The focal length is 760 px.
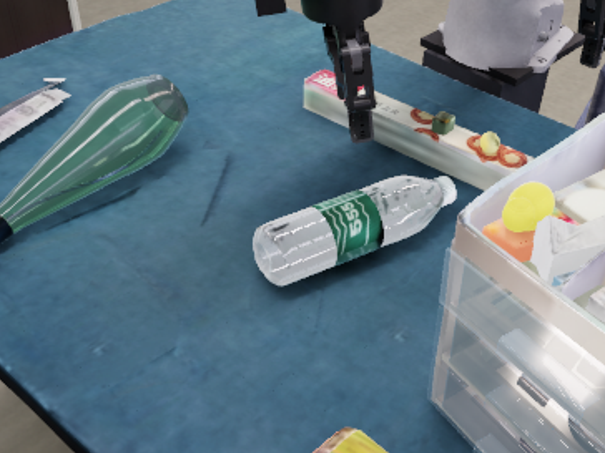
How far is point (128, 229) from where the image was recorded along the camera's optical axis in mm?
790

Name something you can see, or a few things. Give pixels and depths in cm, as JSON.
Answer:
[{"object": "green spray bottle", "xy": [108, 131], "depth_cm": 80.1}, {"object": "yellow rounded toy", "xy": [521, 218], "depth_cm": 46.3}, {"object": "clear water bottle", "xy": [291, 248], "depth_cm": 69.1}]

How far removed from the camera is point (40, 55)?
1.07 metres

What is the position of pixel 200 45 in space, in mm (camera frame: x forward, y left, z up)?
(1111, 146, 262)

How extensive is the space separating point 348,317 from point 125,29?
0.66 metres

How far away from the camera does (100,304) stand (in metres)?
0.71

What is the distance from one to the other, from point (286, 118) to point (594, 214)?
53.2 cm

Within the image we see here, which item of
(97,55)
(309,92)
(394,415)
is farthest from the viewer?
(97,55)

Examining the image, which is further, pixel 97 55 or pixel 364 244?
pixel 97 55

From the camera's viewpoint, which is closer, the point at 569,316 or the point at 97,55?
the point at 569,316

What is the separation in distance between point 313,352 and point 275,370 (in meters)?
0.04

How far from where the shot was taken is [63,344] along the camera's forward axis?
0.67 meters

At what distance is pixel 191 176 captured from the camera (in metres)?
0.86

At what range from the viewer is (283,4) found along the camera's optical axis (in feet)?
2.11

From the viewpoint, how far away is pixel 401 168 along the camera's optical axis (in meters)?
0.88

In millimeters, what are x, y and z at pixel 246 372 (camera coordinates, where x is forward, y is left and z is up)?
(647, 46, -124)

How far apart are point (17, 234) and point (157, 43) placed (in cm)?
43.4

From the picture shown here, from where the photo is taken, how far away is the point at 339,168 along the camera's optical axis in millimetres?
880
